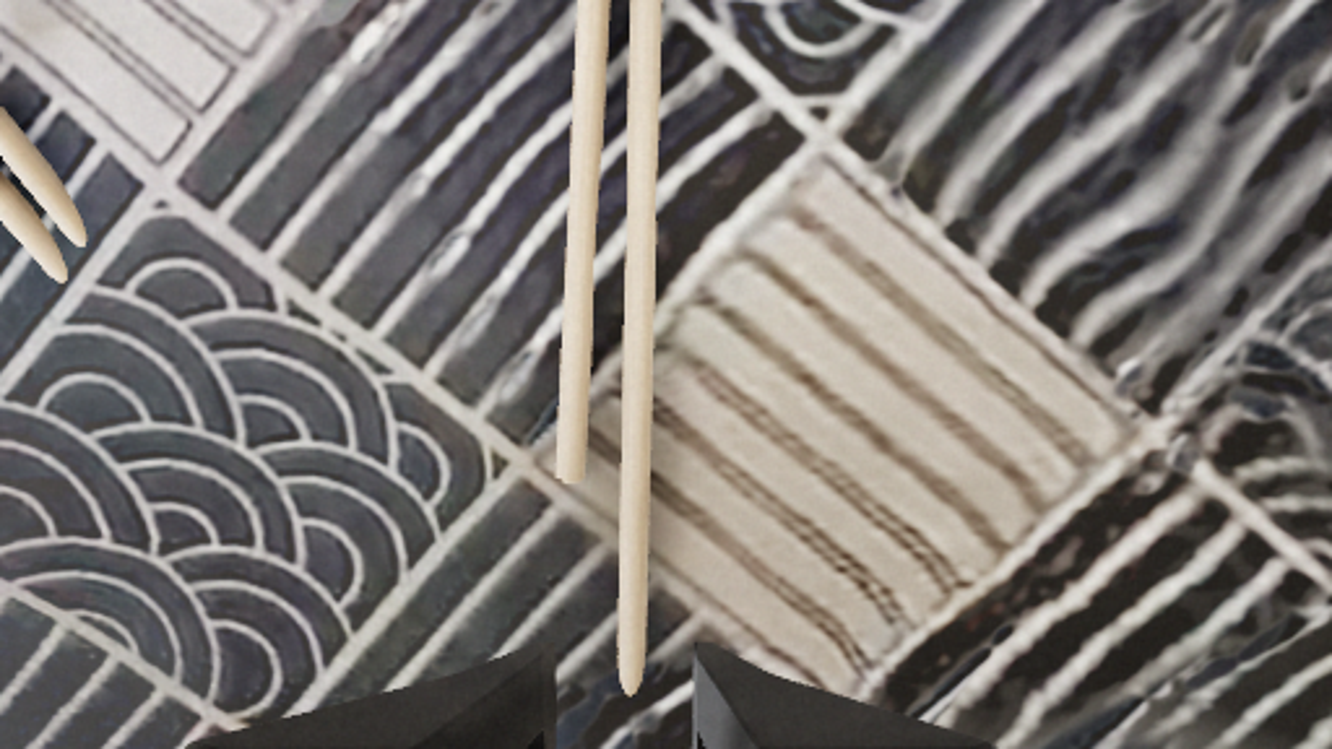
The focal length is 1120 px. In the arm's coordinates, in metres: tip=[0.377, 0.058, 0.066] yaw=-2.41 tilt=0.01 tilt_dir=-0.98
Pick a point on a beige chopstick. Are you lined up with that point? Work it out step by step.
Beige chopstick: at (638, 459)
Where the gripper would land: (632, 571)
Offset right in the image: about 0.002 m
Offset up in the image: about 0.021 m
Image right, in the arm's axes = (cos(yaw), sin(yaw)) = (cos(-2.41), sin(-2.41)) = (-0.744, -0.668)
Image up, in the arm's axes = (-sin(yaw), cos(yaw)) = (0.668, -0.744)
Move = offset right * image right + offset up * image up = 0.002 * (-0.744, -0.668) + 0.021 * (0.668, -0.744) = (0.013, -0.017) m
Goal = tip + move = (0.377, 0.058) + (0.013, -0.017) = (0.390, 0.041) m
Distance to move = sqrt(0.013^2 + (-0.017)^2) = 0.021 m
Lined up (within 0.02 m)? 0.021 >= 0.02, so no
